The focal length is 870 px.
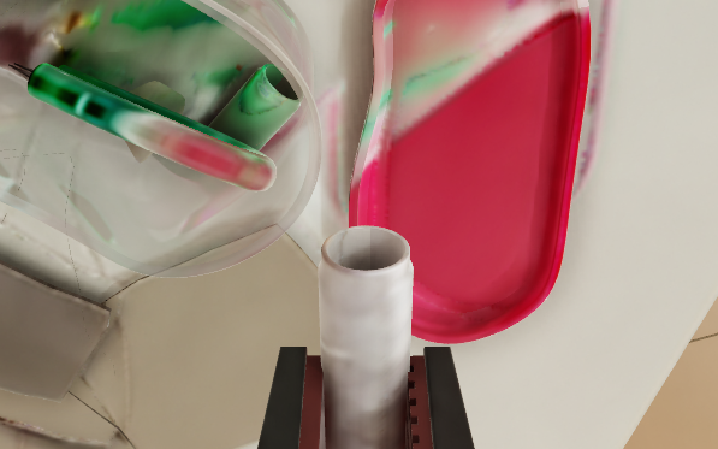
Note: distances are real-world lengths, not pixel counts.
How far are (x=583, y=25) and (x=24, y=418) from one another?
21.8 cm

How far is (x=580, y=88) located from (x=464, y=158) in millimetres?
37

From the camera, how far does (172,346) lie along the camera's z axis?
0.911 ft

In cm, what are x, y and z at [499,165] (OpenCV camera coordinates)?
(3.9, -1.7, 24.5)

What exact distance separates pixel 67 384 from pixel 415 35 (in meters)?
0.158

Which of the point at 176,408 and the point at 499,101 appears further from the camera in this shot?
the point at 176,408

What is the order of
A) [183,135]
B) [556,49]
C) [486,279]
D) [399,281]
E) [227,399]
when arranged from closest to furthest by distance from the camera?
[399,281] < [183,135] < [556,49] < [486,279] < [227,399]

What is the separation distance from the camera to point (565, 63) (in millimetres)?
229

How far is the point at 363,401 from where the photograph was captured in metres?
0.144

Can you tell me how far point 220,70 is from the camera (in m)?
0.223

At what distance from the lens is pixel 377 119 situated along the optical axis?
237mm

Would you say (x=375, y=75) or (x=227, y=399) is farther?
(x=227, y=399)

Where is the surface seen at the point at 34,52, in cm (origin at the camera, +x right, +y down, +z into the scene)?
(-8.2, -4.4, 22.2)

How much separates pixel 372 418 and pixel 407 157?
11.1cm

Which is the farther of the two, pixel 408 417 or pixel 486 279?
pixel 486 279

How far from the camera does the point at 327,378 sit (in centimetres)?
14.6

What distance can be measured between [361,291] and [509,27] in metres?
0.117

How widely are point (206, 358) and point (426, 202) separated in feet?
0.292

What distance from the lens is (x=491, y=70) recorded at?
0.231 metres

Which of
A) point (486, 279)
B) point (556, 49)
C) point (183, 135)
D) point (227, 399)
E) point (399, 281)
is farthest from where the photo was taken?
point (227, 399)

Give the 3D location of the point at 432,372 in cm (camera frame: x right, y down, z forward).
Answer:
(1.2, 2.5, 14.5)

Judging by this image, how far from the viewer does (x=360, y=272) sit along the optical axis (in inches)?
5.18

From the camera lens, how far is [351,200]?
24.2 centimetres
